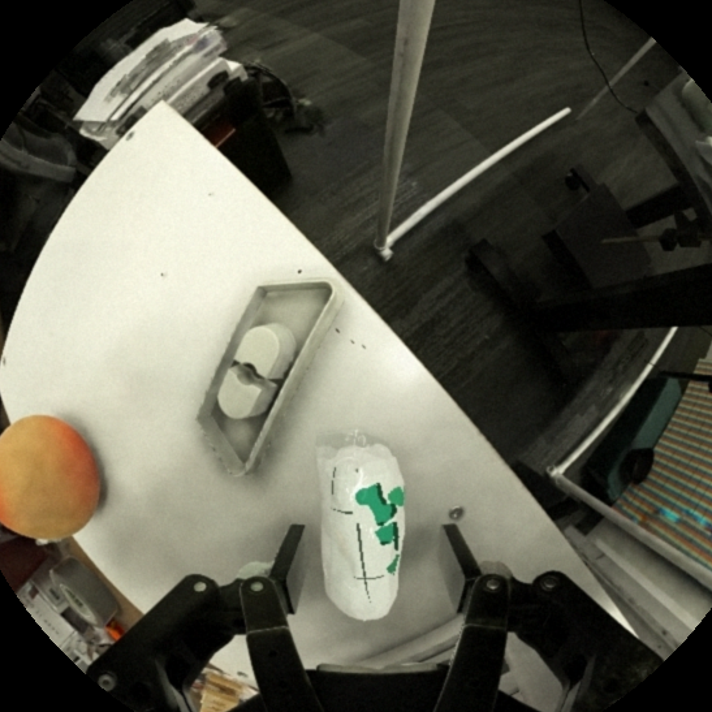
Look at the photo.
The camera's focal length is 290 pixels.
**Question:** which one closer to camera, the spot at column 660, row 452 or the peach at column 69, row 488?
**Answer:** It's the peach at column 69, row 488.

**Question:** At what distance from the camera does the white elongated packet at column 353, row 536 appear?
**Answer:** The depth is 9.7 cm.

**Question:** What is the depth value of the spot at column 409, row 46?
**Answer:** Somewhere near 17.9 cm.

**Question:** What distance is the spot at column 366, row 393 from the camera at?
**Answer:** 11.8 cm from the camera.

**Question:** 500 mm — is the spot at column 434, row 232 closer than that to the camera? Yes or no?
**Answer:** no

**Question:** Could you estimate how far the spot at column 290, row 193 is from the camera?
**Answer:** I'd estimate 94.8 cm.

